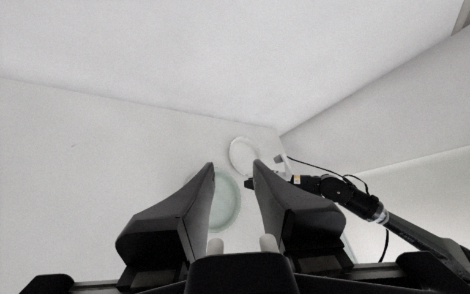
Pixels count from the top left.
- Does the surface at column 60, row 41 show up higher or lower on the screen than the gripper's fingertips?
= higher
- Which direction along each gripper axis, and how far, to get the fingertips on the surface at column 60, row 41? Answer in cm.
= 32.1 left, 14.1 up, 23.4 forward
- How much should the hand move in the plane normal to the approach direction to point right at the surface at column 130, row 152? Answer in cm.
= 26.9 left, 10.0 down
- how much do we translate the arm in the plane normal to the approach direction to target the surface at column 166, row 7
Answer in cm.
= 11.6 left, 19.6 up
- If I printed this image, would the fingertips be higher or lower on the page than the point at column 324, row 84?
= lower
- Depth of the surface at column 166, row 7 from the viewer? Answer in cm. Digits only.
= 25.4
